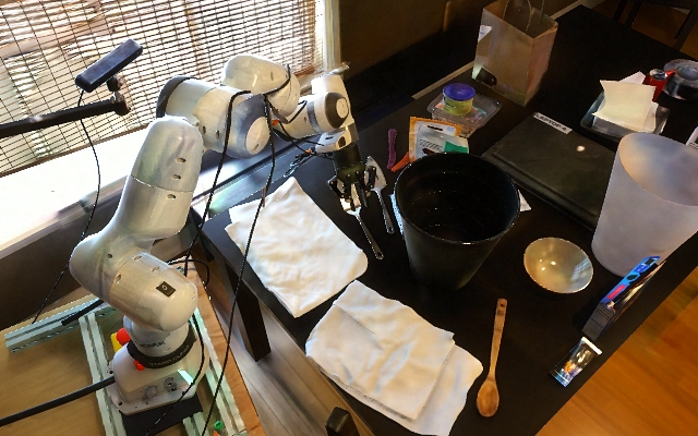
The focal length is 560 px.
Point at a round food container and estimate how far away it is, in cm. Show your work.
Position in the image: (457, 91)
Edges: (442, 92), (475, 92)
Size in pixels = 475 - 442 = 33 px
True size: about 9.8 cm
Depth = focal length * true size / size in pixels = 560 * 9.8 / 33 = 166.3 cm
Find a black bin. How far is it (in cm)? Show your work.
Position in the image: (446, 192)
Edges: (409, 259), (488, 160)
Size in pixels = sqrt((488 - 409)^2 + (259 - 160)^2) = 127 px
True size: about 29.7 cm
Depth = focal length * true size / size in pixels = 560 * 29.7 / 127 = 131.0 cm
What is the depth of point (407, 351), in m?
1.26
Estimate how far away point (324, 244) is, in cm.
147.1
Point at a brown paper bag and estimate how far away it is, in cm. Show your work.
Position in the image: (528, 32)
Edges: (477, 44), (549, 56)
Size in pixels = sqrt((549 - 477)^2 + (56 - 44)^2) = 73 px
True size: about 23.7 cm
Depth = focal length * true size / size in pixels = 560 * 23.7 / 73 = 181.8 cm
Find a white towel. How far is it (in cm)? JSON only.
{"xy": [309, 258], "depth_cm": 145.3}
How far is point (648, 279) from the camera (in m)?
1.24
